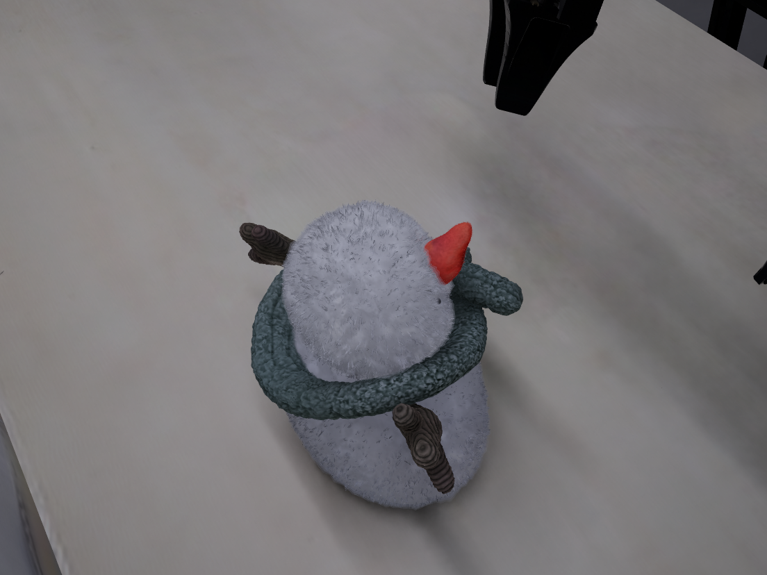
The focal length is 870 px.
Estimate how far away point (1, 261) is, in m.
0.764
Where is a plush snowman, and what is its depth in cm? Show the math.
Location: (334, 274)
Edge pixels: (350, 204), (385, 378)
Span in pixels = √((385 − 350)² + (378 − 204)²) = 177 px
Physical span ≈ 9.8 cm
Depth = focal length × physical span / span in pixels = 870 × 9.8 / 177 = 48.2 cm
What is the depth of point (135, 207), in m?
0.785
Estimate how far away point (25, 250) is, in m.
0.769
